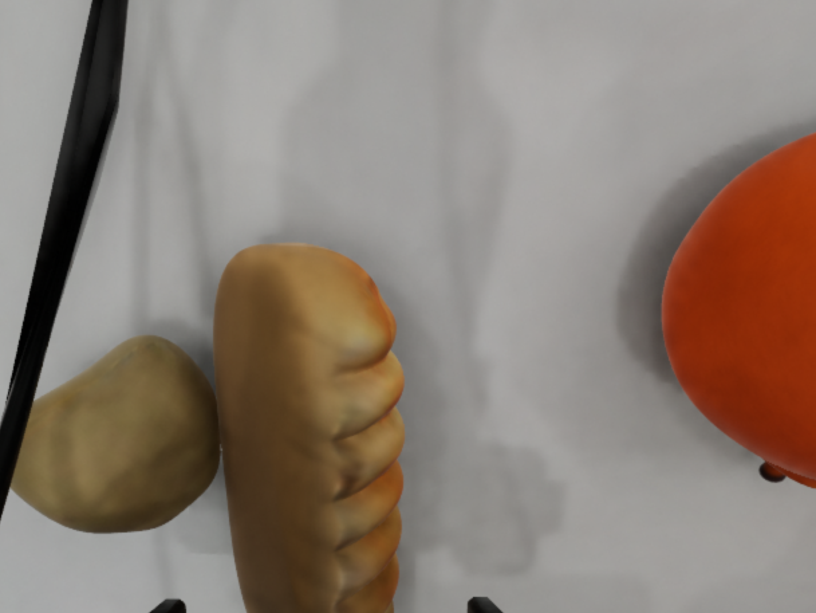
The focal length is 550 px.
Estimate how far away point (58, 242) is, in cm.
13.1
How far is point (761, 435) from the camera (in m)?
0.11
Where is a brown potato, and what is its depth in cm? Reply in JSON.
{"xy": [126, 417], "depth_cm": 14.4}
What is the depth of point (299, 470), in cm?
13.1
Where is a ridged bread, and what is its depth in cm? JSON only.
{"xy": [271, 333], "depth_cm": 12.7}
